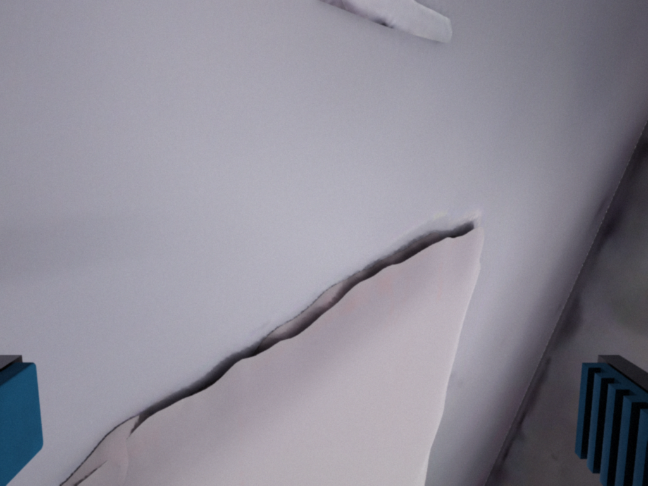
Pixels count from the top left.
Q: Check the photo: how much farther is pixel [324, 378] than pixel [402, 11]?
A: 57 mm
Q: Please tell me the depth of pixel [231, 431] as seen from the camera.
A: 265 mm
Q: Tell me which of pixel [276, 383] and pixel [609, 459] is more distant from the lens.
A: Pixel [276, 383]
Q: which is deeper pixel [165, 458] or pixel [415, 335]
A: Pixel [415, 335]
